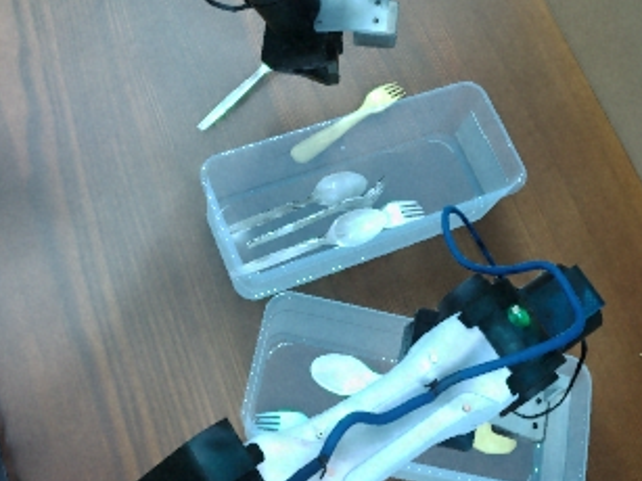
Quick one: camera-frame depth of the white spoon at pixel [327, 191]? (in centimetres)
109.8 centimeters.
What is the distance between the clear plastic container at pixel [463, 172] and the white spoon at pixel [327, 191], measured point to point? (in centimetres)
16.1 centimeters.
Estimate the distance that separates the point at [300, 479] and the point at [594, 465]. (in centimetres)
61.5 centimeters.
